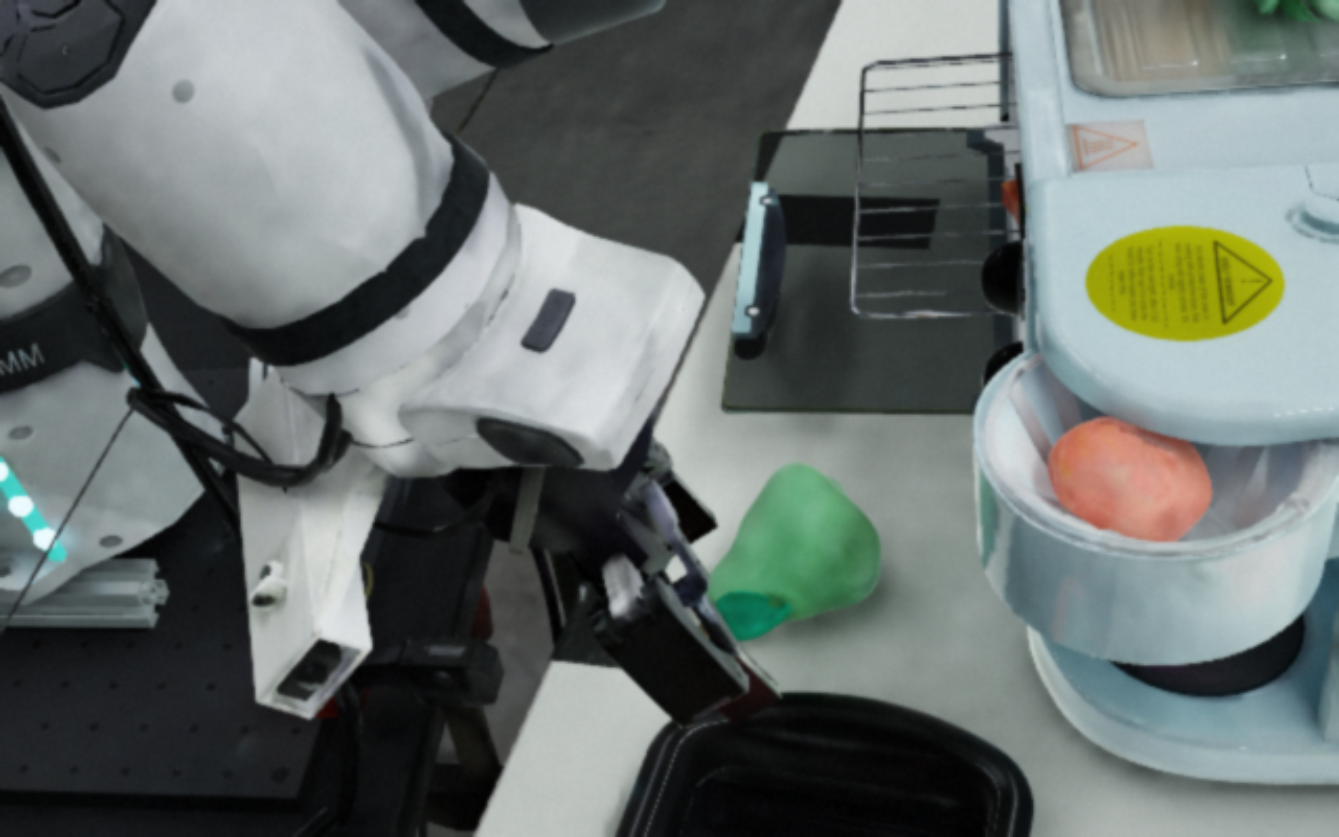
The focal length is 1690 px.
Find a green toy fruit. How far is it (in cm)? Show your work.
Location: (804, 524)
Edges: (747, 510), (828, 610)
Apparent span = sqrt((828 - 747)^2 + (610 - 510)^2) = 129 px
True span ≈ 5.7 cm
Depth = focal length * true span / apparent span = 1690 * 5.7 / 129 = 74.7 cm
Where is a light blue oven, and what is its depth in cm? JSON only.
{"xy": [1164, 291], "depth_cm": 57.8}
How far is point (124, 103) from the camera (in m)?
0.414
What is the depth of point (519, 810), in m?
0.705
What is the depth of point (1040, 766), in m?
0.688
